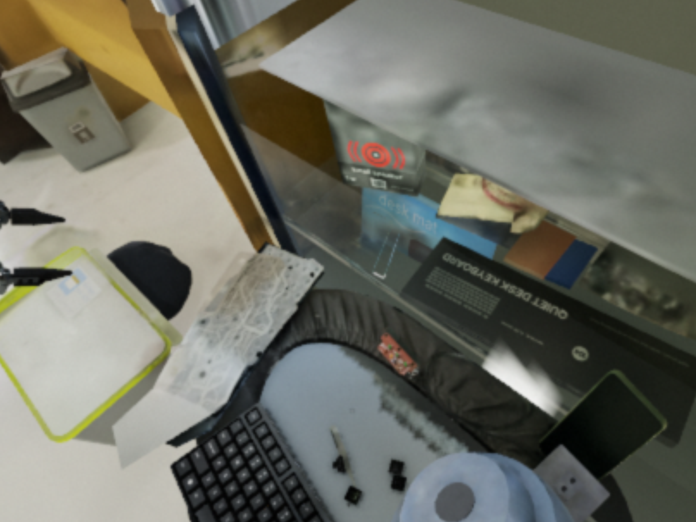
Give the depth of the dark wrinkled fabric at pixel column 355, row 328 relative to the camera.
A: 41.7 cm
B: 73.7 cm
B
Camera-to-patterned membrane sheet at pixel column 214, row 348 range?
A: 37.5 cm
B: 74.7 cm
B
The grey trash bin at pixel column 47, row 99 vs the phone at pixel column 602, row 422: is the first one nearer the camera?
A: Yes
B: No
B
From the camera, how far is pixel column 24, row 336?
A: 116.5 cm
B: 221.4 cm
A
How much is the distance from pixel column 648, row 276 to pixel column 193, row 385?
A: 71.0 cm
B: 118.2 cm
A
Is distance camera to pixel column 135, row 252 smaller than 200 cm?
A: No
B: Yes
B
Depth of pixel column 285, row 293 from the viewer?
A: 78.4 cm
B: 39.4 cm
A
please estimate depth for pixel column 374, row 304
A: 40.9 cm
B: 75.5 cm
C: 139.2 cm
D: 22.2 cm
B
